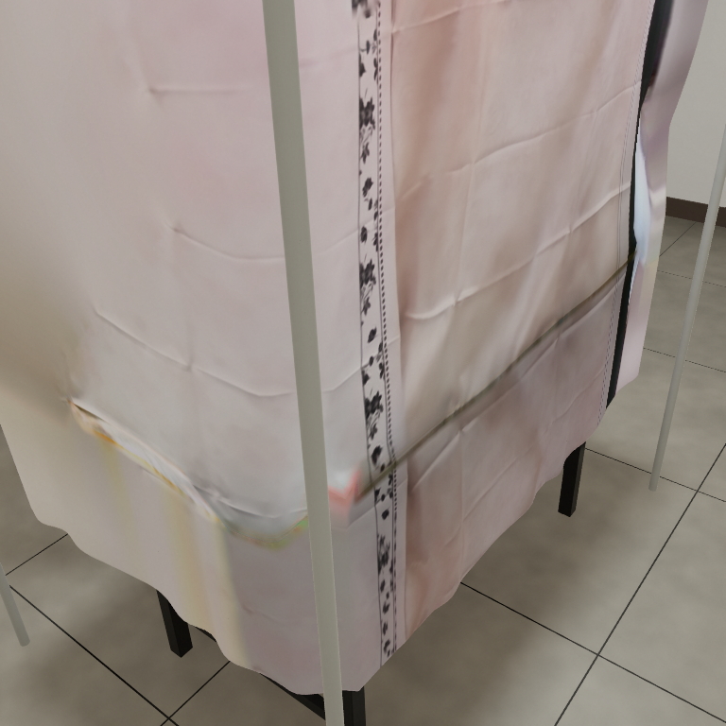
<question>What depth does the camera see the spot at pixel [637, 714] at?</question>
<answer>1.54 metres</answer>
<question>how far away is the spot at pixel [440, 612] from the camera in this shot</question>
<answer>1.77 metres</answer>
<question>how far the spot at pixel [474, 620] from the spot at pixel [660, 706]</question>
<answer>0.41 metres</answer>
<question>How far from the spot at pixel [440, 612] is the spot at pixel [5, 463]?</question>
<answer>1.35 metres</answer>
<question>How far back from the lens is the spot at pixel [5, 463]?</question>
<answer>2.28 metres</answer>
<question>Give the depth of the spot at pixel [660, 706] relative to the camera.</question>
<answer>1.55 metres</answer>
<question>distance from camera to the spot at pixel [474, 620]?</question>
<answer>1.74 metres</answer>
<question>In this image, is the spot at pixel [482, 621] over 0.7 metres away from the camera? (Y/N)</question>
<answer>Y</answer>
